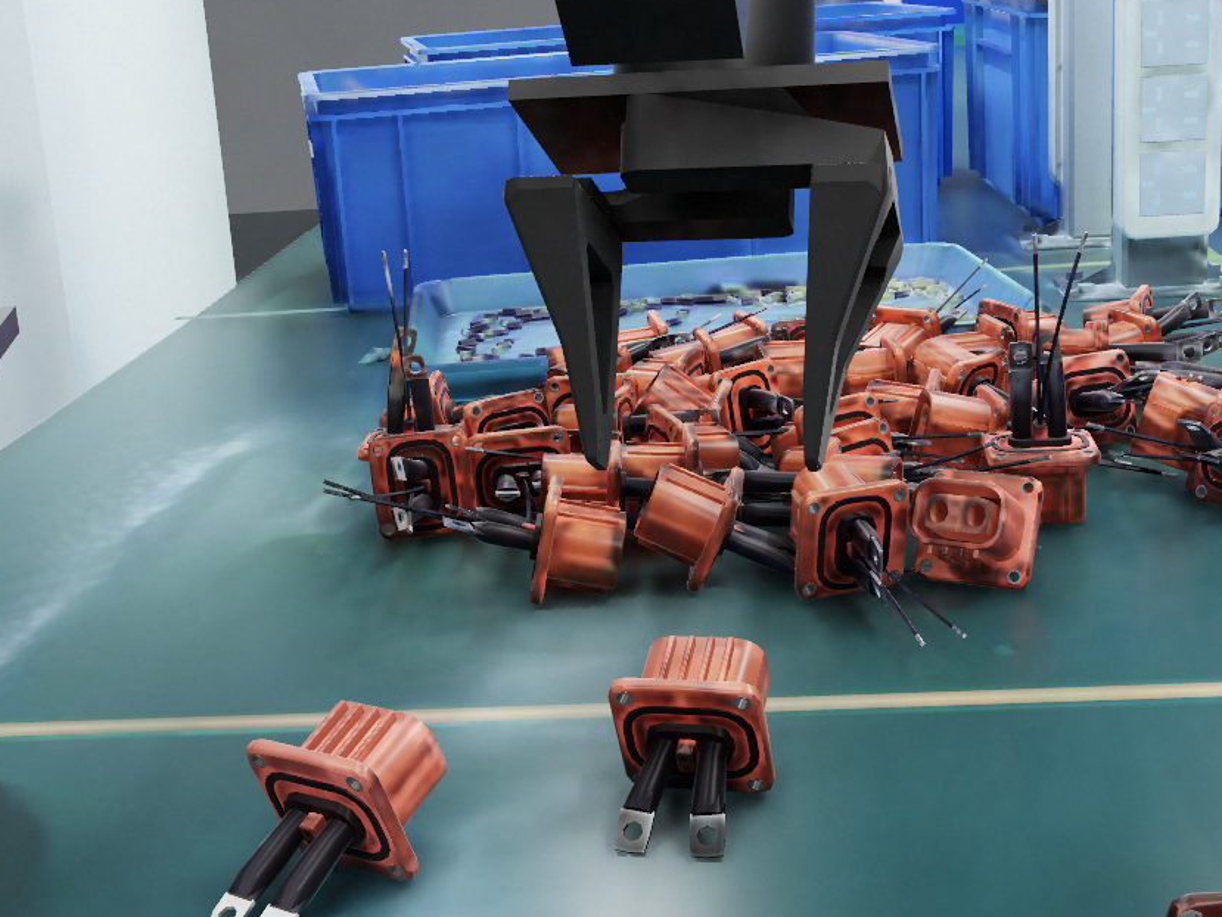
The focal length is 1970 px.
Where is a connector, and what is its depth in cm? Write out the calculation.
Pixel: (997, 519)
Opposite edges: (908, 520), (1037, 535)
Size in pixels = sqrt((1037 - 908)**2 + (535 - 520)**2) = 130 px
Actual size ~ 4.4 cm
Distance from the camera = focal length * actual size / size in pixels = 1970 * 4.4 / 130 = 66.7 cm
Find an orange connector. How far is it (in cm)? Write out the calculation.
Pixel: (723, 702)
Opposite edges: (620, 749), (770, 743)
Size in pixels = sqrt((770 - 620)**2 + (749 - 743)**2) = 150 px
Actual size ~ 4.0 cm
Distance from the camera = focal length * actual size / size in pixels = 1970 * 4.0 / 150 = 52.5 cm
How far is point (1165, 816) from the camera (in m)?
0.487
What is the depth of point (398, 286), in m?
1.216
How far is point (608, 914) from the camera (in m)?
0.457
